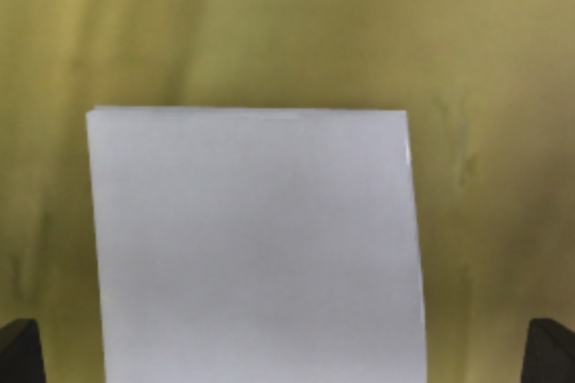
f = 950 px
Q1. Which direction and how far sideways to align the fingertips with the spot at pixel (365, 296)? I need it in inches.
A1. right by 0.5 inches

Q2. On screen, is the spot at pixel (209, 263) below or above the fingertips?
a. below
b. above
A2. b

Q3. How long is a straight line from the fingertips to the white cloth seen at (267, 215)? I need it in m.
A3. 0.023 metres

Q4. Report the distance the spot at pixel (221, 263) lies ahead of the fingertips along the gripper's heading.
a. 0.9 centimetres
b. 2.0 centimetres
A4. b

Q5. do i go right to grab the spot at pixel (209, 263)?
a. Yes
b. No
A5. b

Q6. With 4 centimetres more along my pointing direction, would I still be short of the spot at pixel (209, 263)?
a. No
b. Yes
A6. a

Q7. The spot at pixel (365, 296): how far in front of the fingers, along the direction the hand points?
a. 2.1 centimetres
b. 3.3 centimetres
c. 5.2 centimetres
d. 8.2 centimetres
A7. a

